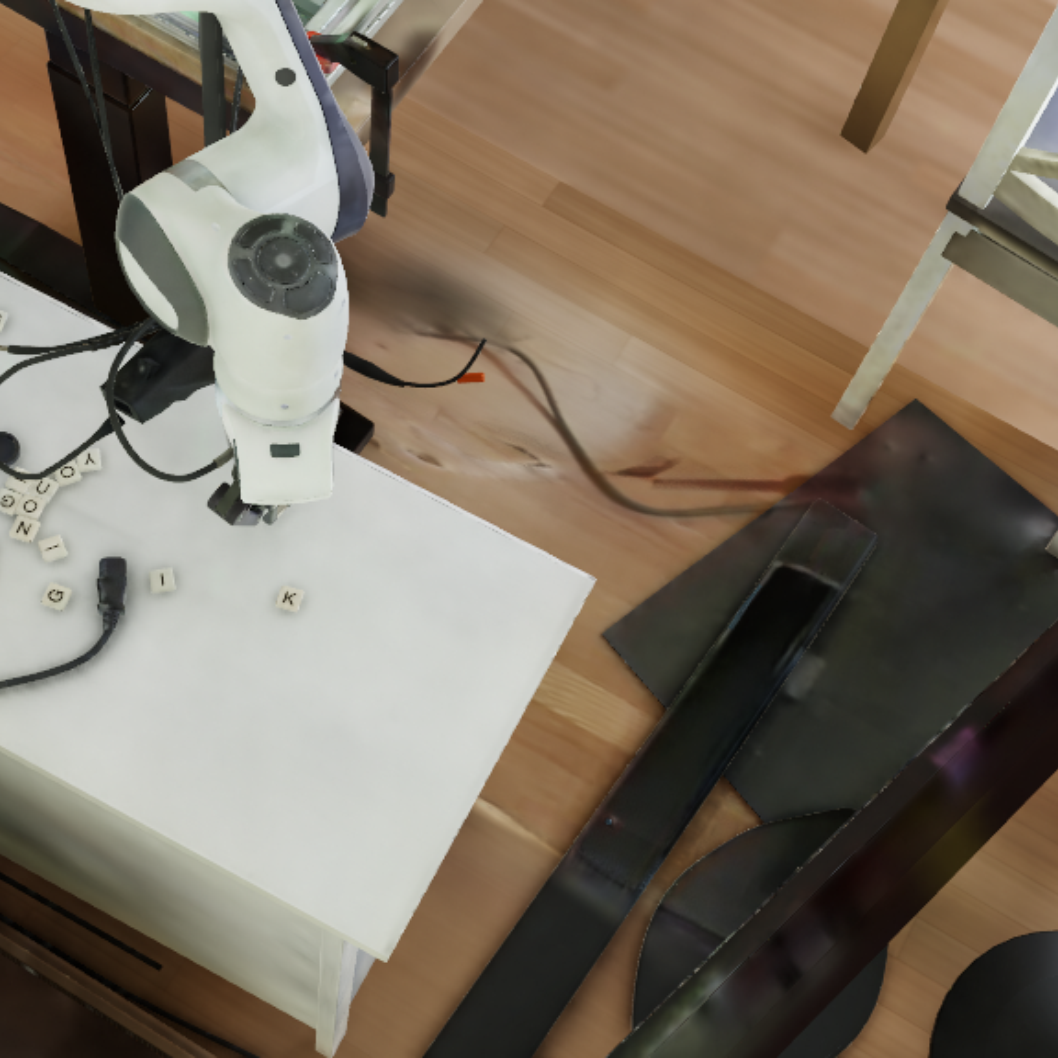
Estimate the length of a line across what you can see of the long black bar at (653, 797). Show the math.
Real span ≈ 9.5 cm
Edges: (621, 775), (688, 823)
Apparent span = sqrt((688 - 621)^2 + (823 - 775)^2) = 82 px
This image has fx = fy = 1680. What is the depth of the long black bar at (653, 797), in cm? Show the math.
Depth = focal length * real span / apparent span = 1680 * 9.5 / 82 = 194.6 cm
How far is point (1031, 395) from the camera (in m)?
2.29
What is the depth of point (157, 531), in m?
1.38
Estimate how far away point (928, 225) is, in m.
2.40
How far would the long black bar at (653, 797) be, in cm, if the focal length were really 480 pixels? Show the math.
Depth = focal length * real span / apparent span = 480 * 9.5 / 82 = 55.6 cm
